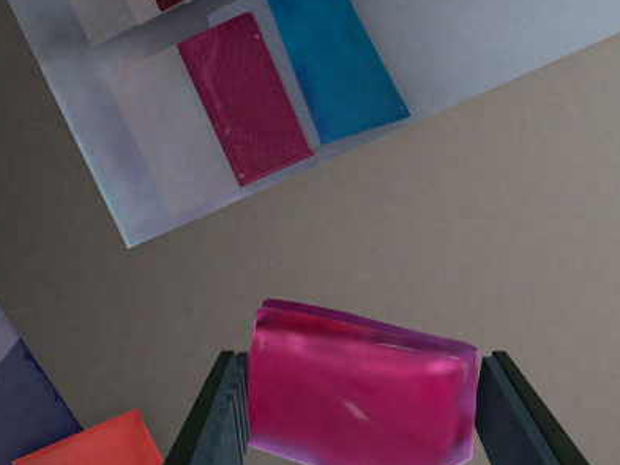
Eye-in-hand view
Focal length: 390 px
Can you tell me the distance from the gripper's fingers to the blue packet at 322,33? Roughly is fine.
Answer: I'd put it at 0.13 m.
